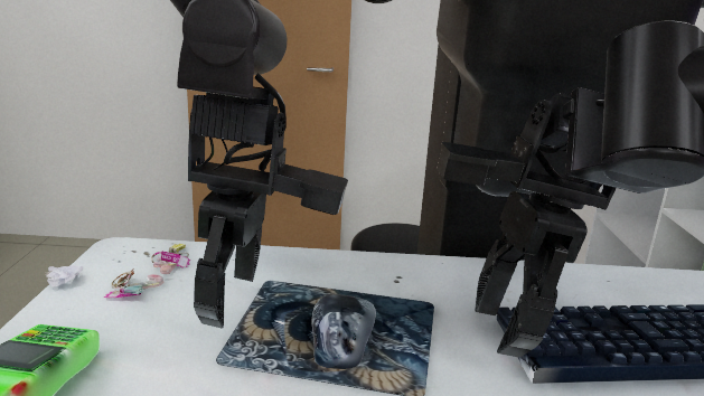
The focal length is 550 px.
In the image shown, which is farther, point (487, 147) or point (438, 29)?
point (438, 29)

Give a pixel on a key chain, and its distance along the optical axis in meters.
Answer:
[137,286], 0.710 meters

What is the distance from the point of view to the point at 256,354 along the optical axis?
61.9 cm

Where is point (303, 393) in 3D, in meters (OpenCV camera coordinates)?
(-0.050, 0.200, 0.570)

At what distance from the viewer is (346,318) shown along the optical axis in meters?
0.633

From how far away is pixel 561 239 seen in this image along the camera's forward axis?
57.5cm

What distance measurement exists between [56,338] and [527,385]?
500 mm

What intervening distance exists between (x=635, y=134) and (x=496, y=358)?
0.314 m

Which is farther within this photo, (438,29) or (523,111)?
(438,29)

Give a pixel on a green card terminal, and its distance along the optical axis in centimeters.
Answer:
[30,360], 51.2 centimeters

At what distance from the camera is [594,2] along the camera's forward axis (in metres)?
0.595

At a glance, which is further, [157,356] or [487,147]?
[487,147]

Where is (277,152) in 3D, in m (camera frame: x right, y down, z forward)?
(-0.082, -0.049, 0.595)

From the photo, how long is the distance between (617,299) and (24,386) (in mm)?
723

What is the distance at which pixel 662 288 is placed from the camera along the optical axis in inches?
32.37

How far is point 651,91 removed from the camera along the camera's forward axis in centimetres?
44.5

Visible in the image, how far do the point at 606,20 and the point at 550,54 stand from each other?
65mm

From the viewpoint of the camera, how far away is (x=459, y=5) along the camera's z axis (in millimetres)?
664

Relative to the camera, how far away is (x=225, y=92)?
1.722 feet
